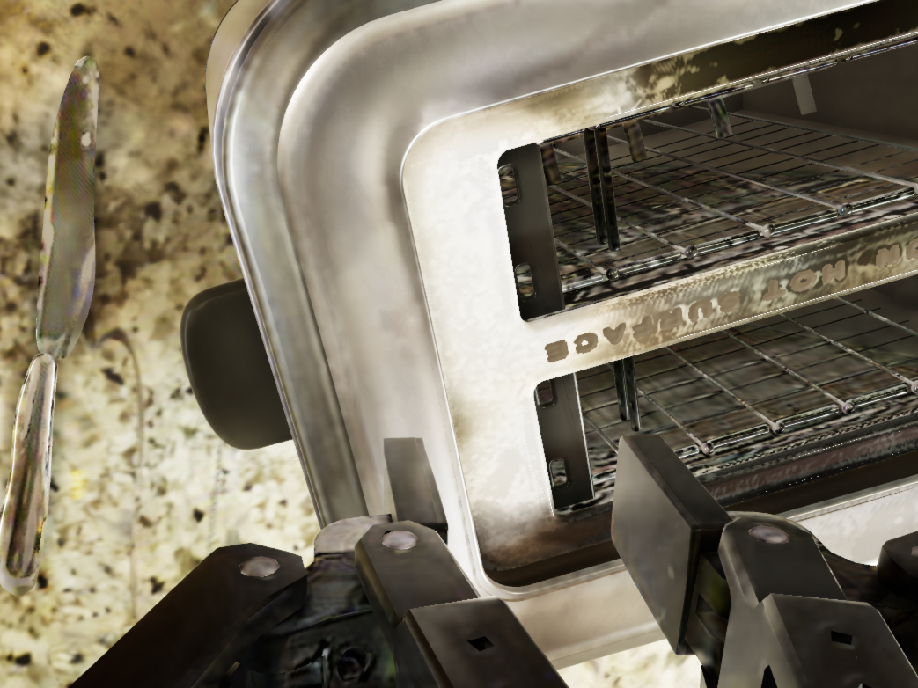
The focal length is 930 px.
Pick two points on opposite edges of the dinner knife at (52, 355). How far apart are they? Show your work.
Actual span ≈ 23.3 cm
Edges: (19, 595), (94, 59)
Span in the image = √((94 - 19)² + (595 - 59)²) = 541 px
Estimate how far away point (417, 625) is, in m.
0.10
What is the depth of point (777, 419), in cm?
26.6
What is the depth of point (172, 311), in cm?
39.0
